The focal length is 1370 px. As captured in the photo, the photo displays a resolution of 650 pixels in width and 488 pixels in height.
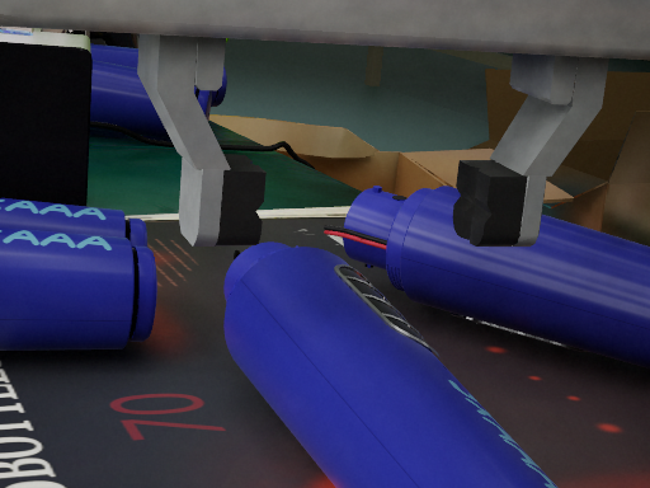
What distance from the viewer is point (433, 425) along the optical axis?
27.3 centimetres

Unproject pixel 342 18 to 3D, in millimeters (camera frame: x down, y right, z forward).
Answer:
(-46, 4, 280)

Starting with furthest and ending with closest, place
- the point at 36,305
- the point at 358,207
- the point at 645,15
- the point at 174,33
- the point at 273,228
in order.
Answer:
the point at 273,228
the point at 358,207
the point at 36,305
the point at 645,15
the point at 174,33

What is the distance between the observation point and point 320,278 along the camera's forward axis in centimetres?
34.5

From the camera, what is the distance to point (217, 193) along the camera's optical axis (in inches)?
11.46

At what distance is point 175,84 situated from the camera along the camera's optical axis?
11.04 inches

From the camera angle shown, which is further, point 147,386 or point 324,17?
point 147,386

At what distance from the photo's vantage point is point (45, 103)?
0.43 meters

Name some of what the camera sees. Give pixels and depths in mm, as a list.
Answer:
- blue casing [357, 372]: 300 mm

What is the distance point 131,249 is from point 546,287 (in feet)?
0.42

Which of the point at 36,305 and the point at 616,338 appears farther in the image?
the point at 616,338

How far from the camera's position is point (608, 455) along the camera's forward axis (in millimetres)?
357

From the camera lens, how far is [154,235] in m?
0.53

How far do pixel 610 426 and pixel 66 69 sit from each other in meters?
0.20

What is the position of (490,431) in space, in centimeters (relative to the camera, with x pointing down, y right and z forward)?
(3.7, 3.3, 27.2)

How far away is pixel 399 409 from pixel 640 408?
0.443 feet

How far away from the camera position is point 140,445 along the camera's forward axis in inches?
13.23

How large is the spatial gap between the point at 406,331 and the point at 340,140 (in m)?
1.33
